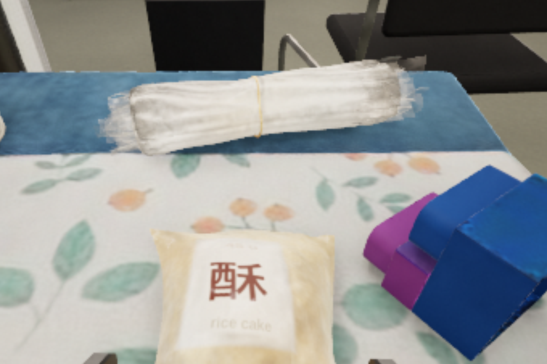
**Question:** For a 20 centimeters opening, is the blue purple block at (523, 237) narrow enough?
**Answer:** Yes

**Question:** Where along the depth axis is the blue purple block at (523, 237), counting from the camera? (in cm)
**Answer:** 16.8 centimeters

